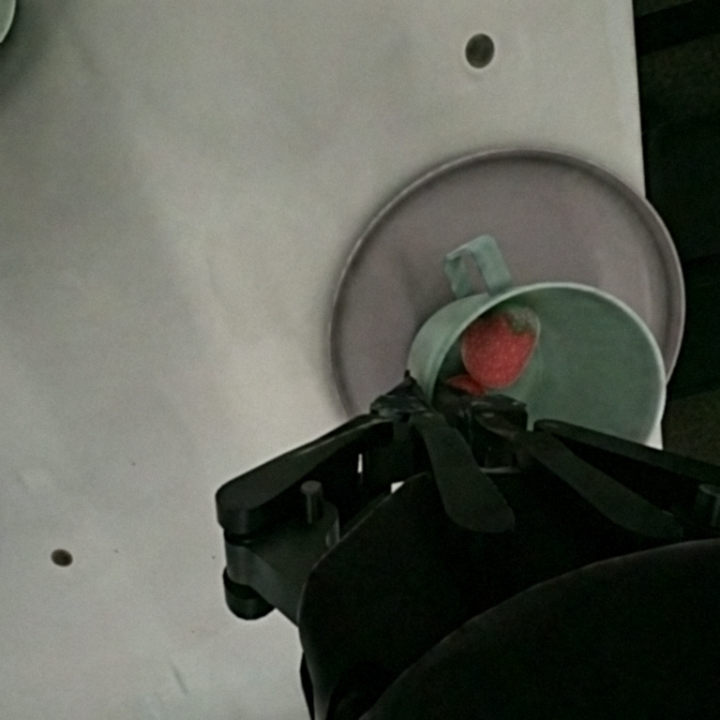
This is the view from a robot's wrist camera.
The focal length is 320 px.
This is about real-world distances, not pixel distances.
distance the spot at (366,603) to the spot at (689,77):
56.8 inches.
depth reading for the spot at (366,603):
1.8 inches.
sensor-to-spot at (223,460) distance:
10.9 inches.
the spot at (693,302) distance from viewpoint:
33.3 inches.
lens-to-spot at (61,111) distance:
8.6 inches.
